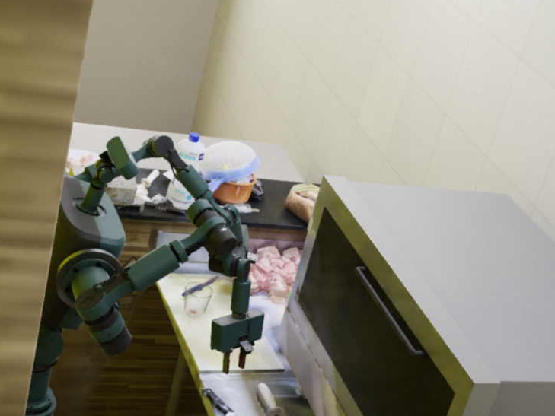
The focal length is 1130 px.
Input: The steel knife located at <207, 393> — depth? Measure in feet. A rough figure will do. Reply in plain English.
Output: The steel knife located at <207, 393> is at a depth of 10 feet.
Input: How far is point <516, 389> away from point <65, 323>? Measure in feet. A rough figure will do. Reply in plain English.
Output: The estimated distance from point <65, 323> to point <516, 389> is 4 feet.
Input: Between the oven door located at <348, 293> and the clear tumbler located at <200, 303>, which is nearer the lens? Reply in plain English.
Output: In this photo, of the clear tumbler located at <200, 303> and the oven door located at <348, 293>, the one closer to the camera is the oven door.
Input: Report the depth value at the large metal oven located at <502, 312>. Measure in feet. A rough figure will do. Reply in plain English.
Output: The large metal oven located at <502, 312> sits 8 feet from the camera.
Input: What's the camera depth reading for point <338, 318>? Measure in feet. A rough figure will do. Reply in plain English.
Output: The distance from the camera to point <338, 318> is 9 feet.
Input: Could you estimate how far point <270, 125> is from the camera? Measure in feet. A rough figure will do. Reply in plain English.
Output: The z-distance from the camera to point <270, 125> is 17 feet.
